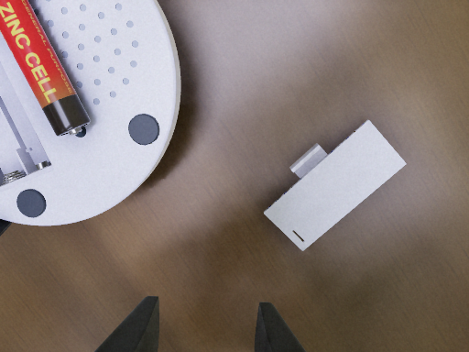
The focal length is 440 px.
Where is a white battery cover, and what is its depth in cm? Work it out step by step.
Position in the image: (365, 154)
Opposite edges: (276, 225), (382, 135)
Span in pixels = sqrt((382 - 276)**2 + (225 - 135)**2) = 139 px
Real span ~ 5.3 cm
Distance from the camera = focal length * real span / span in pixels = 440 * 5.3 / 139 = 16.8 cm
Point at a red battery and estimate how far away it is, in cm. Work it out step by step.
Position in the image: (45, 84)
Opposite edges: (23, 74), (57, 57)
Span in pixels = sqrt((57 - 23)**2 + (74 - 57)**2) = 38 px
Real span ~ 1.0 cm
Distance from the camera = focal length * real span / span in pixels = 440 * 1.0 / 38 = 11.6 cm
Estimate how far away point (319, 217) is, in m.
0.175
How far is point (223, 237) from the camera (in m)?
0.181
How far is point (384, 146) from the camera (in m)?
0.167
